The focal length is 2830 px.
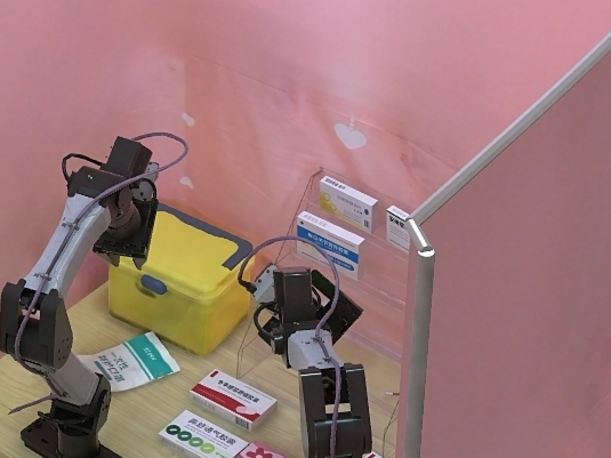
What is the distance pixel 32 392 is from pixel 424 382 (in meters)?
1.377

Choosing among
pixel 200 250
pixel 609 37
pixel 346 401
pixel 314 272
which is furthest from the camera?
pixel 200 250

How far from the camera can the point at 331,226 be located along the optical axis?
4504mm

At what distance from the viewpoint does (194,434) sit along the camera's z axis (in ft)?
14.778

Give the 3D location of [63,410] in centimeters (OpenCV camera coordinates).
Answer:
(-37.8, 28.4, 442.0)

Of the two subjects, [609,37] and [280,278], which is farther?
[280,278]

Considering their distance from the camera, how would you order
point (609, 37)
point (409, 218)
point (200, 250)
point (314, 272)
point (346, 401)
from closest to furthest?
point (409, 218) → point (609, 37) → point (346, 401) → point (314, 272) → point (200, 250)

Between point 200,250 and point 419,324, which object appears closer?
point 419,324

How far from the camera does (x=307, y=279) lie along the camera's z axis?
4.205 metres

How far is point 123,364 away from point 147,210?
36.3 centimetres

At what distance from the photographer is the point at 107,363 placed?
4.640 m

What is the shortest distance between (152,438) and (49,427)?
165mm

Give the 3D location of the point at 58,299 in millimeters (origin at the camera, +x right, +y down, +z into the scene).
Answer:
(-357, 102, 4091)

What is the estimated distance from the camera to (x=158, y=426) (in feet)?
14.896

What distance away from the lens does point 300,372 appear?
3.950m

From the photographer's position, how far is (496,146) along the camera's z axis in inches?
133.25

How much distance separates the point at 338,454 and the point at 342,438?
0.027m

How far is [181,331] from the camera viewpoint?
15.307 feet

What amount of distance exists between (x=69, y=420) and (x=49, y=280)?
13.66 inches

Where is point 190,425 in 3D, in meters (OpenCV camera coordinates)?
(-0.184, 0.314, 4.521)

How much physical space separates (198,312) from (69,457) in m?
0.354

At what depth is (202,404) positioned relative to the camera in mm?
4576

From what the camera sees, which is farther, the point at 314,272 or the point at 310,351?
the point at 314,272
